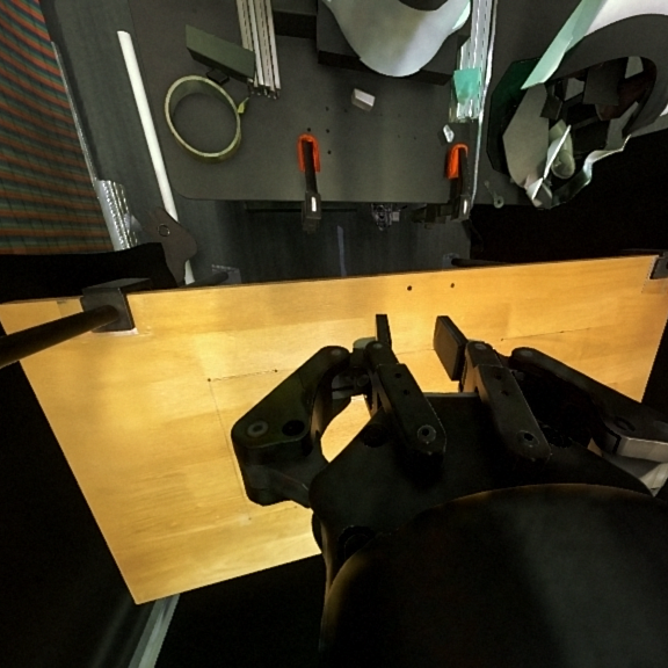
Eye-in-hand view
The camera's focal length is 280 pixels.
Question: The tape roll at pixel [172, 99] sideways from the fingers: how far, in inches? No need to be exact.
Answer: 10 inches left, roughly.

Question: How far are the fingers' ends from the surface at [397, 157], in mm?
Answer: 371 millimeters in a straight line.

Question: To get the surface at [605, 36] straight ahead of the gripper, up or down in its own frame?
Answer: Move up.

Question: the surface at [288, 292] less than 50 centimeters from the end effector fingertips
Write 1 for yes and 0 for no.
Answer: 1

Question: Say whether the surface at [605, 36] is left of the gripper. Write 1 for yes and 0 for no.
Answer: 0

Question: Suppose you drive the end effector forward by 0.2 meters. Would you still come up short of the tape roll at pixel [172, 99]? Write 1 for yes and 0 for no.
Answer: 1

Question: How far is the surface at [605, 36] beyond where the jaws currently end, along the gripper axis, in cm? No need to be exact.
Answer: 26 centimeters more.

